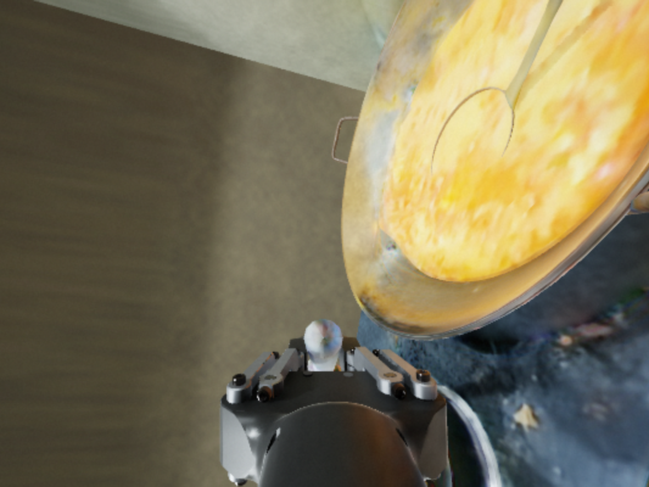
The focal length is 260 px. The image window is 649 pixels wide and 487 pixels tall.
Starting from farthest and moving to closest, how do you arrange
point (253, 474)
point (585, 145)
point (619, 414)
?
1. point (619, 414)
2. point (585, 145)
3. point (253, 474)

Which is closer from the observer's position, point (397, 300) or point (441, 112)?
point (397, 300)

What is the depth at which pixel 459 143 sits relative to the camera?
38.0cm

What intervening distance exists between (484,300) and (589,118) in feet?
0.57

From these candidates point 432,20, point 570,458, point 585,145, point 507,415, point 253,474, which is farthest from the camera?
point 432,20

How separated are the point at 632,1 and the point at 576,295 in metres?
0.26

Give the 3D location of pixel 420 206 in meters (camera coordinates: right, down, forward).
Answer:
(0.153, -0.062, 0.447)

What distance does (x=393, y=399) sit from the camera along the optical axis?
0.358 feet

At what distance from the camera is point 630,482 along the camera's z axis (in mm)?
248

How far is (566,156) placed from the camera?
24.5cm

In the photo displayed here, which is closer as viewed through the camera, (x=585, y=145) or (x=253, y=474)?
(x=253, y=474)

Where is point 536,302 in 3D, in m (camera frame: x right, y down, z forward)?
(0.251, 0.071, 0.337)

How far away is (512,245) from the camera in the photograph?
0.28 meters

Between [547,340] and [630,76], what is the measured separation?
0.26m

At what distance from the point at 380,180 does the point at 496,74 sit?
253 millimetres

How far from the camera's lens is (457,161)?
0.38 meters

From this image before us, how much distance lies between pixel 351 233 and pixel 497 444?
1.245ft

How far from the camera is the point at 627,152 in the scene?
203 mm

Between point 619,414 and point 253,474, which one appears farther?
point 619,414

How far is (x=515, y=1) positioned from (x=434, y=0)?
0.12 metres

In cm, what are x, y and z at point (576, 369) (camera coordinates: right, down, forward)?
(25.7, 13.1, 29.2)

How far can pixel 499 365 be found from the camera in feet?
1.21

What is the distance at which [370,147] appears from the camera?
1.855 ft
